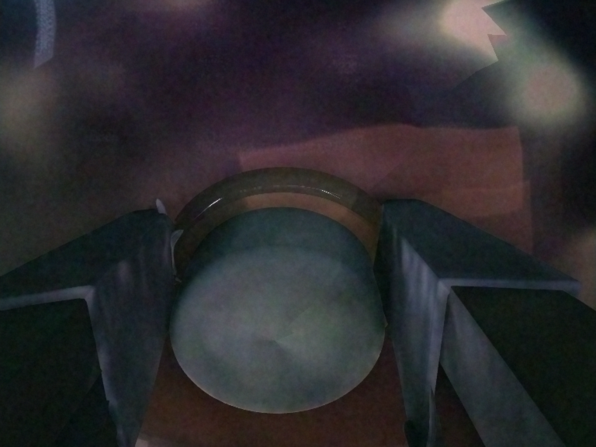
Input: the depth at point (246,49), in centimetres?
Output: It's 8.2 centimetres away.
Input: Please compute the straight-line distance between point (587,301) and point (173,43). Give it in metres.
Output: Just about 0.070 metres.
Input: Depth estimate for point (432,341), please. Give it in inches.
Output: Somewhere near 2.6 inches.
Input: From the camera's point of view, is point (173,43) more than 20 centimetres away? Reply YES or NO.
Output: NO
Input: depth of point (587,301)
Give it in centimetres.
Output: Roughly 10.3 centimetres.
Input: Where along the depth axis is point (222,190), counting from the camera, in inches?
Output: Maybe 3.5 inches.
